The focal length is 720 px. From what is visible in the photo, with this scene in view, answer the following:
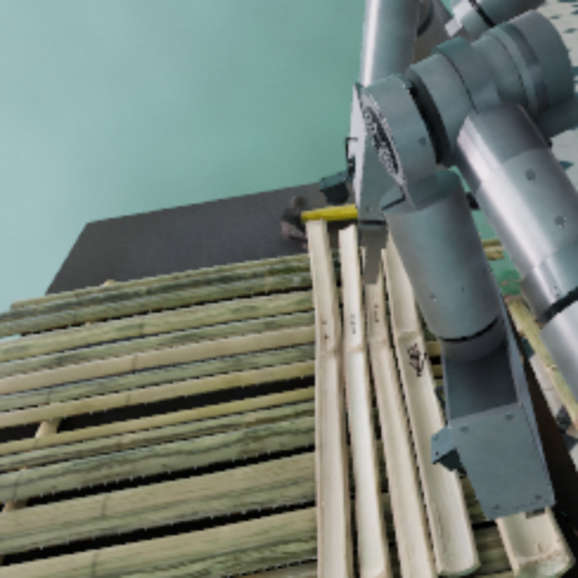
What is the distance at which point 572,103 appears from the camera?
0.366 meters

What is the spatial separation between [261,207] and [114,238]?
24.2cm

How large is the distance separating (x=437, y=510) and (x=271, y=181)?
1.126 m

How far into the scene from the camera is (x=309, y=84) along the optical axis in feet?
4.874

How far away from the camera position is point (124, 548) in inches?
24.68

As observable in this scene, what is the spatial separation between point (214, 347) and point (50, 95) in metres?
0.904

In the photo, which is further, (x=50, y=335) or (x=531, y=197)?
(x=50, y=335)

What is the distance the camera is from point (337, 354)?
77.3 centimetres

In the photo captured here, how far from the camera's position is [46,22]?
147.2 centimetres

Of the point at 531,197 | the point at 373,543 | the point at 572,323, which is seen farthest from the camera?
the point at 373,543

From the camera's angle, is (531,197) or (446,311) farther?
(446,311)

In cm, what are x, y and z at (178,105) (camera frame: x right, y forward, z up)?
(-21.3, 153.2, 36.5)

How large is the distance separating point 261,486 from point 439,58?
1.373 feet

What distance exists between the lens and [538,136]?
0.352m

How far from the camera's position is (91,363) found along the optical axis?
0.887 m

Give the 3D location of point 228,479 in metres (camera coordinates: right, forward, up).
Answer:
(-0.053, 0.661, -0.174)

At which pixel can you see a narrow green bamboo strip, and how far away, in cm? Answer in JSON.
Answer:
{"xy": [140, 425], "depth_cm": 77.1}

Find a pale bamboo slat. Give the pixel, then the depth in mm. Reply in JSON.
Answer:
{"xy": [399, 446], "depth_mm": 638}

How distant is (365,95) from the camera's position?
0.375 meters
